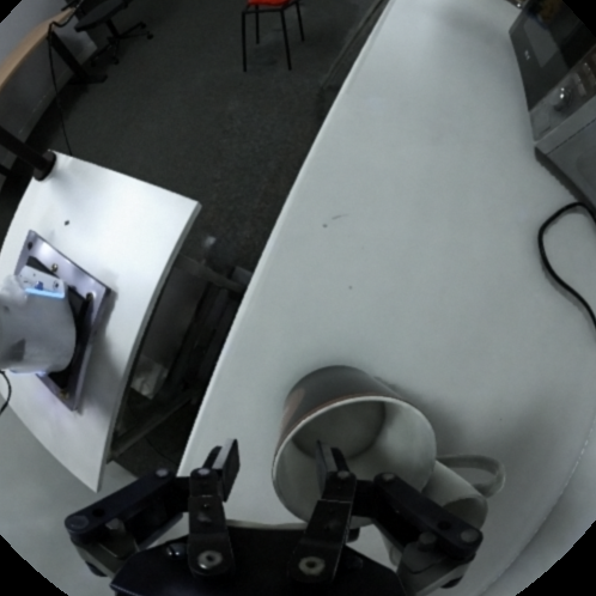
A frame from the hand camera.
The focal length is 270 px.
The estimated depth of the black power cable near [567, 289] from the camera is 20.2 cm.
Straight-line distance, the black power cable near [567, 289] to the spot at pixel [232, 56]: 198.8 cm.
In this image, the depth of the spot at pixel [241, 247] is roughly 111.8 cm.
The distance from the camera to the spot at pixel [420, 74] is 23.2 cm.
The spot at pixel [503, 275] has a depth from the camera of 21.8 cm.
